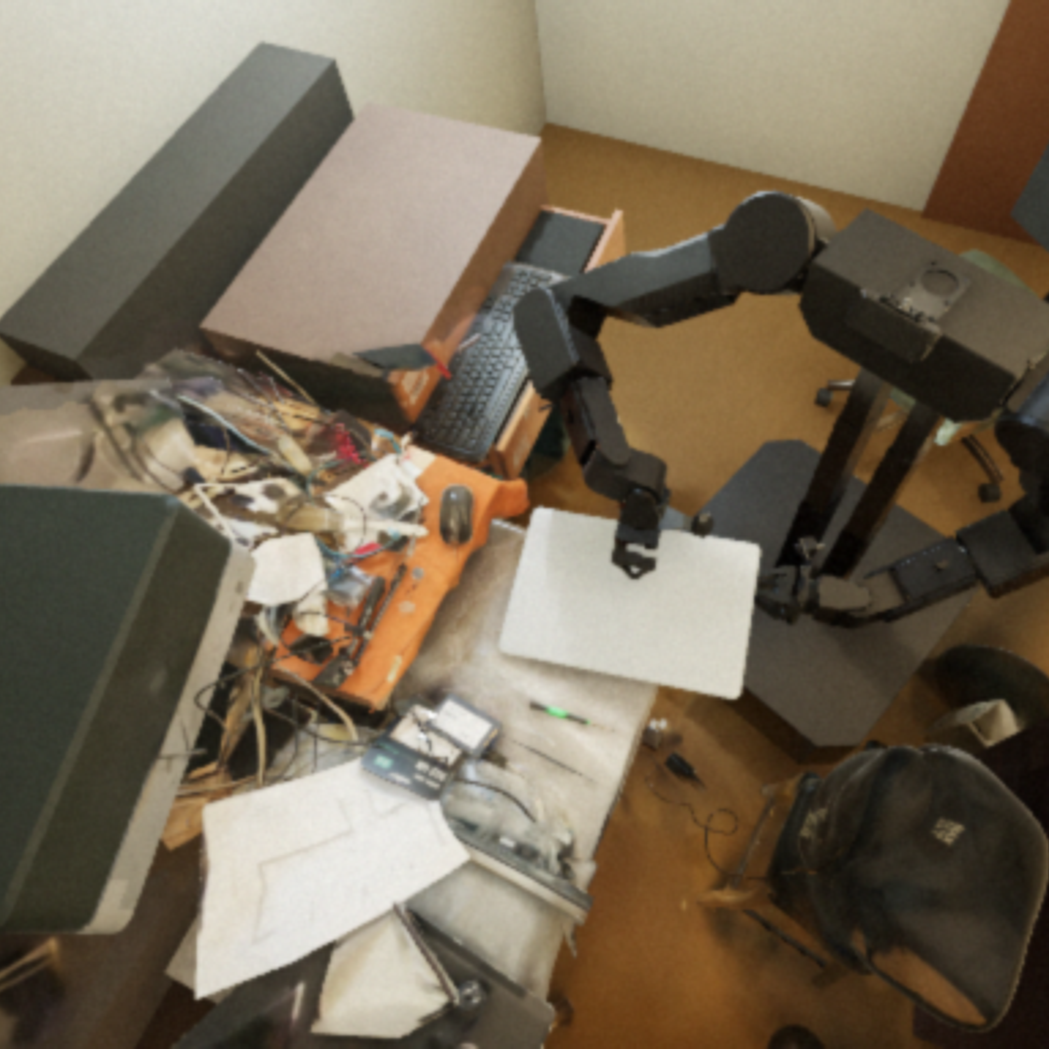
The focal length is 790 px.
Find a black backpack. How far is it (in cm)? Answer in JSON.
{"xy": [921, 902], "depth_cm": 104.3}
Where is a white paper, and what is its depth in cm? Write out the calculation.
Location: (260, 848)
Edge pixels: (278, 784), (336, 936)
Span in the image = sqrt((336 - 278)^2 + (936 - 784)^2) = 163 px
Physical span: about 20.6 cm
Depth = focal length * physical span / span in the image = 790 * 20.6 / 163 = 99.8 cm
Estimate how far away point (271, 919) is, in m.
0.965
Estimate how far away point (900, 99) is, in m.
2.381
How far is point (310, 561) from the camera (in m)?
1.185
